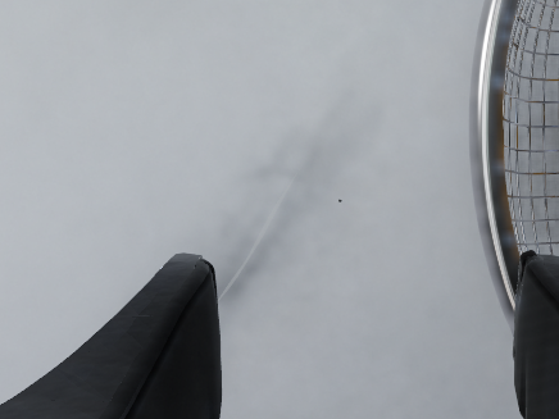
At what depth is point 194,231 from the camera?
22.7cm

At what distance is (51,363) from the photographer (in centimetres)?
22.2

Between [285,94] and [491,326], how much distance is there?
8.7 cm

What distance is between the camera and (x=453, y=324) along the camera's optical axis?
0.771 ft

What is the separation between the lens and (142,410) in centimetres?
8.6

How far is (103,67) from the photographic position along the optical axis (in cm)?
22.5

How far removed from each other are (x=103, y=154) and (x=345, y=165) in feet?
0.218

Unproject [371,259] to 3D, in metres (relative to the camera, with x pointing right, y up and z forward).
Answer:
(0.025, -0.014, 0.233)

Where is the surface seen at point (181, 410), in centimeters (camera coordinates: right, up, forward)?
(-1.2, -2.4, 10.2)

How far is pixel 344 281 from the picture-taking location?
9.12 inches

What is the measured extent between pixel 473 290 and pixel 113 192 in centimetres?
10.4

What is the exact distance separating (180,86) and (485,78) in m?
0.092

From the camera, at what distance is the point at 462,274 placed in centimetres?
23.6

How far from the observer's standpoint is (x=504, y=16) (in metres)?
0.166

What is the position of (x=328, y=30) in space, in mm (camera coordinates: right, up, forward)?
(14, 50, 232)

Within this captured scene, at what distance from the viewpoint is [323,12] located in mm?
232

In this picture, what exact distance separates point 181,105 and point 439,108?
72 mm
